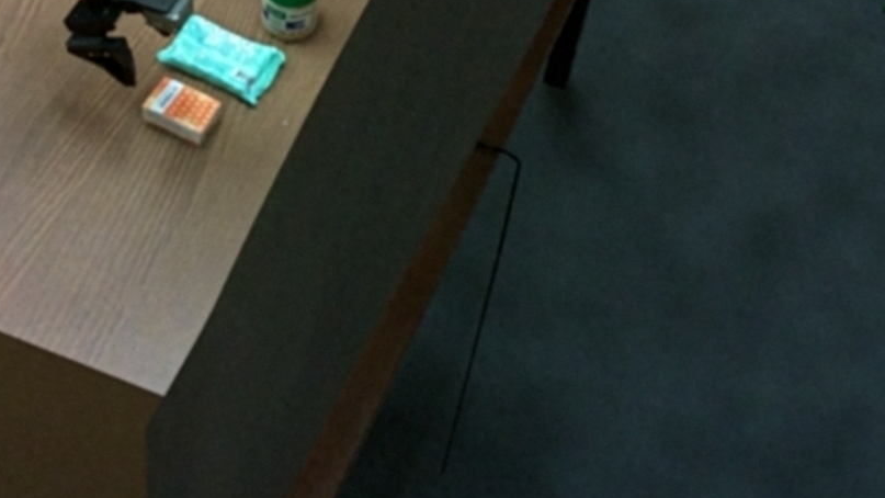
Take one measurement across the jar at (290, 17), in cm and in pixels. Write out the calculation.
Actual size ≈ 6.5 cm
Opposite edges: (261, 15), (316, 19)
Size in the image = √((316 − 261)² + (19 − 15)²) = 55 px
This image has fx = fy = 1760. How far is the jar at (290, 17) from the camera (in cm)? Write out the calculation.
Depth = focal length × actual size ÷ size in the image = 1760 × 6.5 ÷ 55 = 208.0 cm
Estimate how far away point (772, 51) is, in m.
3.094
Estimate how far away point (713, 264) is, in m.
2.804
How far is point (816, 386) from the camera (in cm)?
267.9
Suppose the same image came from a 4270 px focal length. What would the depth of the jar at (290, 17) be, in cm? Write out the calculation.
Depth = focal length × actual size ÷ size in the image = 4270 × 6.5 ÷ 55 = 504.6 cm
